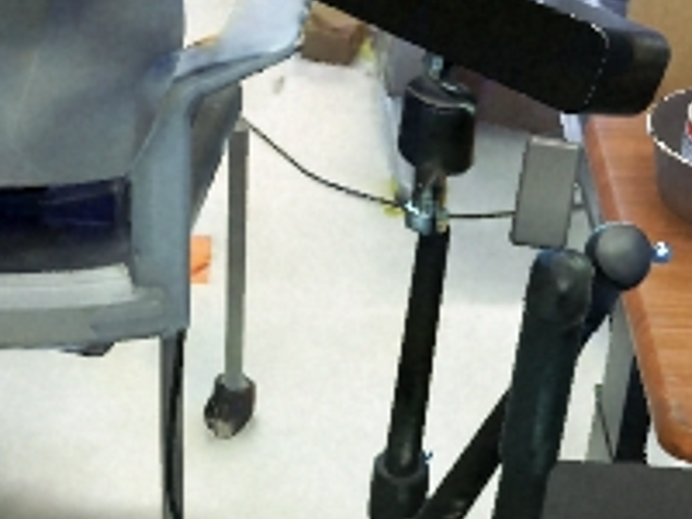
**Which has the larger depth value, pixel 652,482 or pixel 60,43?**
pixel 60,43

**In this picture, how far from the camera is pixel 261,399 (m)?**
2.21 metres

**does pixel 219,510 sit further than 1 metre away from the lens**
yes

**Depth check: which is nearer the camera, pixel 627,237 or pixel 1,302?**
pixel 627,237

